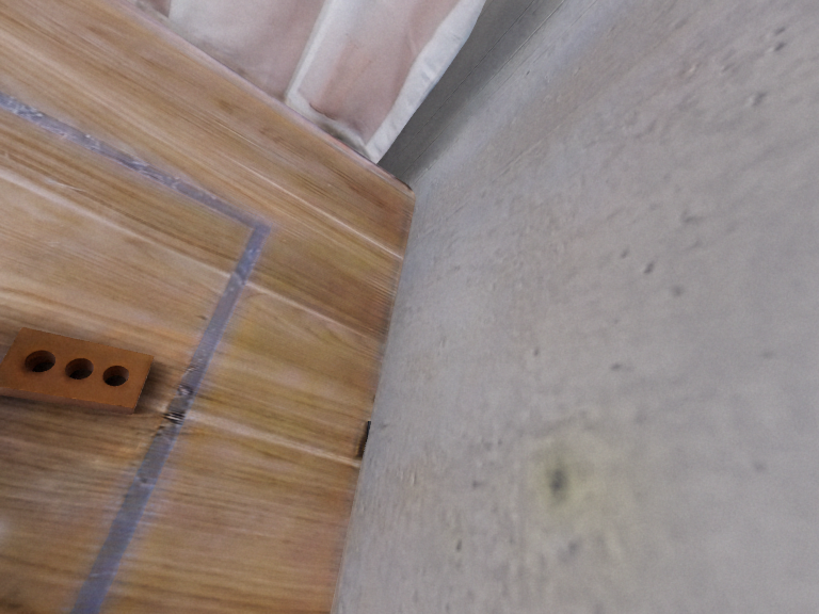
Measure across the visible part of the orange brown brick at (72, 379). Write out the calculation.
Actual size ≈ 6.0 cm
Endpoints: (67, 405), (81, 340)
Size in pixels = √((81 - 67)² + (405 - 340)²) = 66 px
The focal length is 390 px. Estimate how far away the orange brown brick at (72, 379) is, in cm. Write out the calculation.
Depth = focal length · actual size / size in pixels = 390 · 6.0 / 66 = 35.5 cm
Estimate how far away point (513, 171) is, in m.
0.511
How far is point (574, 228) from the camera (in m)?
0.371
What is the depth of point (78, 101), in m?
0.474
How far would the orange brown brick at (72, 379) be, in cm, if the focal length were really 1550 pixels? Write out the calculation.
Depth = focal length · actual size / size in pixels = 1550 · 6.0 / 66 = 140.9 cm
